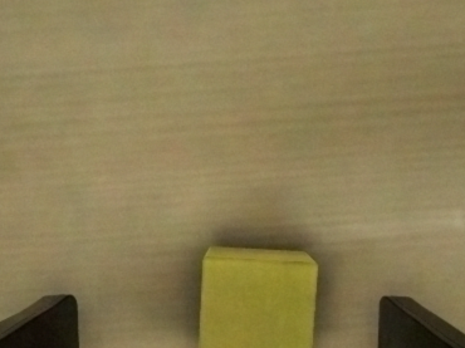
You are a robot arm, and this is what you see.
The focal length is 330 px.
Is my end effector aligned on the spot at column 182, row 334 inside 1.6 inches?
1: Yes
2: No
1: Yes
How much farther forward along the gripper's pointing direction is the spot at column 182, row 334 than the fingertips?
0.3 inches
